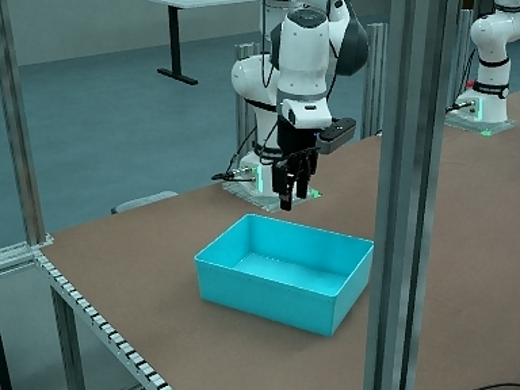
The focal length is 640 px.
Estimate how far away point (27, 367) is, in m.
2.341
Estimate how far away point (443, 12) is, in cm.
53.6
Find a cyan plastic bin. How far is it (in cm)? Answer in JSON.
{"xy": [260, 247], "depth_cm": 156.9}
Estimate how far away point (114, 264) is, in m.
1.545
